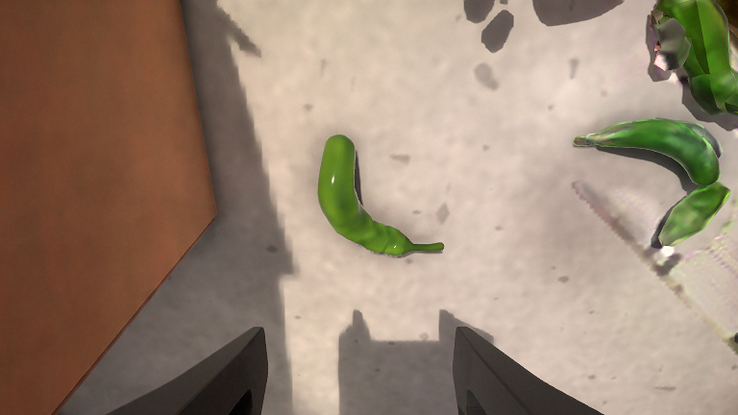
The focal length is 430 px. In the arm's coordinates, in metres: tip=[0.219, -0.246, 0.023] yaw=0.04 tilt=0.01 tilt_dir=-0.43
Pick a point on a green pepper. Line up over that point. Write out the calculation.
Green pepper: at (674, 135)
Spot straight below the gripper: (362, 186)
Offset right in the image: about 0.142 m
Offset up in the image: about 0.028 m
Image right, in the arm's axes = (cos(yaw), sin(yaw)) = (cos(0.04), sin(0.04)) = (0.999, 0.040)
Image up, in the arm's axes = (-sin(yaw), cos(yaw)) = (-0.040, 0.999)
Move = offset right * image right + offset up * image up = 0.142 * (0.999, 0.040) + 0.028 * (-0.040, 0.999) = (0.141, 0.034) m
Goal = tip + move = (0.219, -0.246) + (0.141, 0.034) = (0.360, -0.212) m
Distance to move = sqrt(0.141^2 + 0.034^2) = 0.145 m
Lined up before moving (within 0.02 m)? 0.145 >= 0.02, so no
